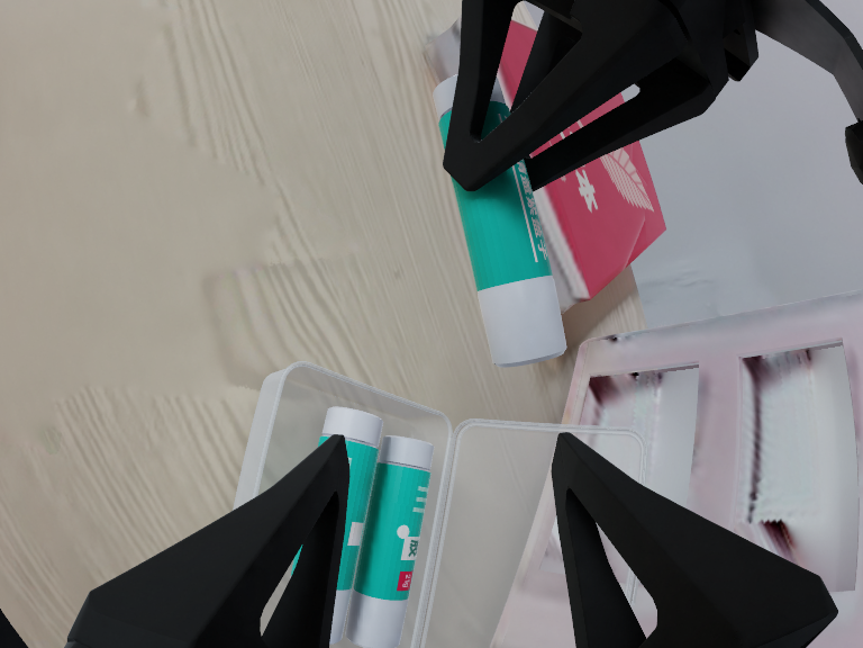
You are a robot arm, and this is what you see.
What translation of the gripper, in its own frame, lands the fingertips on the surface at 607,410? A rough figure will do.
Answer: Measured from the fingertips in the end effector's frame, the surface at 607,410 lies 12 cm to the right, 11 cm down and 16 cm forward.
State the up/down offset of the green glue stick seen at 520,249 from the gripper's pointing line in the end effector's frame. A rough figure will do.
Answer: Jog 4 cm up.
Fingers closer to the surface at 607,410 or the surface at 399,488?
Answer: The surface at 399,488 is closer.
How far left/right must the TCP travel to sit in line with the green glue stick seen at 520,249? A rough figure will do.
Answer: Roughly 2 cm to the right.
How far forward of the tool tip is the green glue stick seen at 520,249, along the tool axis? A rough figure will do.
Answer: About 4 cm.
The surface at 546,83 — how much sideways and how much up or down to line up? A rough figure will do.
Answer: The offset is 2 cm to the right and 9 cm up.
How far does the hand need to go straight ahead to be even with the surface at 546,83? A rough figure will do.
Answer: 3 cm more.
